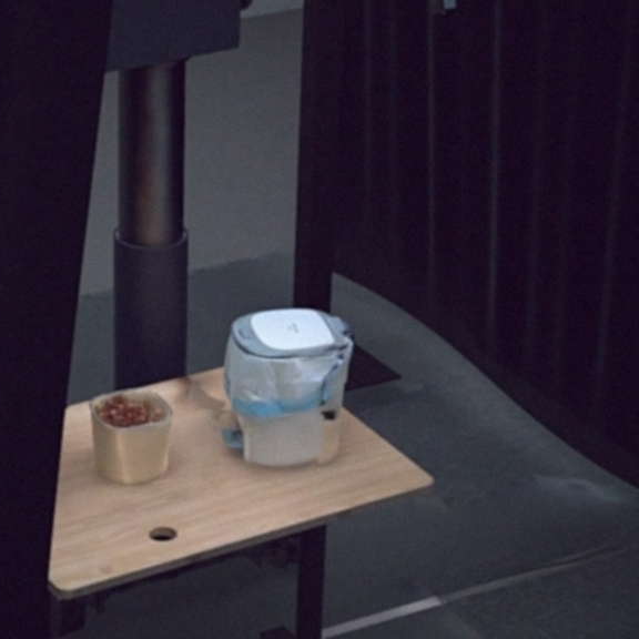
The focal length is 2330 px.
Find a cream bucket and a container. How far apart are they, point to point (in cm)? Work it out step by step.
Cream bucket: at (151, 448), depth ≈ 438.3 cm
Container: at (155, 404), depth ≈ 446.1 cm
Difference across the image ≈ 8.1 cm
Depth difference = 446.1 − 438.3 = 7.8 cm
Total distance = √(difference across the image² + depth difference²) = √(8.1² + 7.8²) = 11.2 cm
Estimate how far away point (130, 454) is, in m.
4.372
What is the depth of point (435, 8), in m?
4.573
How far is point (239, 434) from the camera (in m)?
4.538
